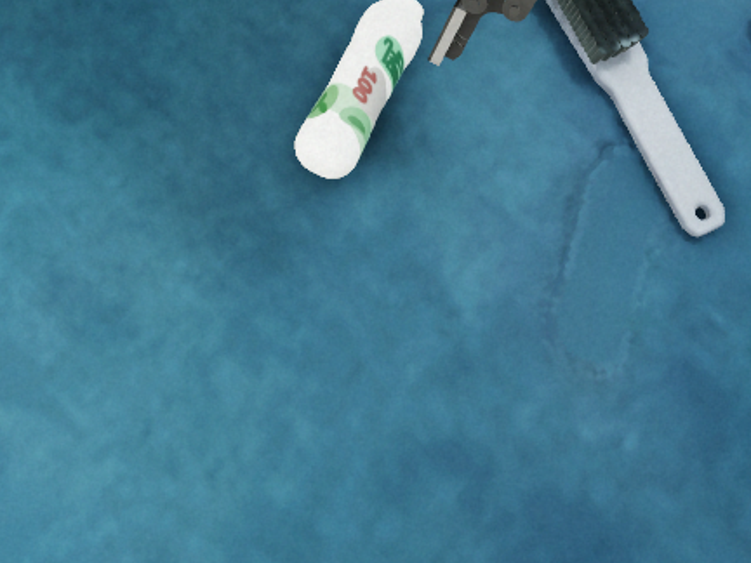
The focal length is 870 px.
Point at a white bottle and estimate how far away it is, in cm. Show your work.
Position in the image: (378, 37)
Edge pixels: (335, 70), (389, 98)
Apparent size = sqrt((389 - 335)^2 + (98 - 70)^2) = 61 px
Physical size: about 3.3 cm
Distance from the camera = focal length * physical size / apparent size = 870 * 3.3 / 61 = 47.1 cm
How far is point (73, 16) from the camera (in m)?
0.50
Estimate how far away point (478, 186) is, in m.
0.51
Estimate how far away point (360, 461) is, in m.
0.48
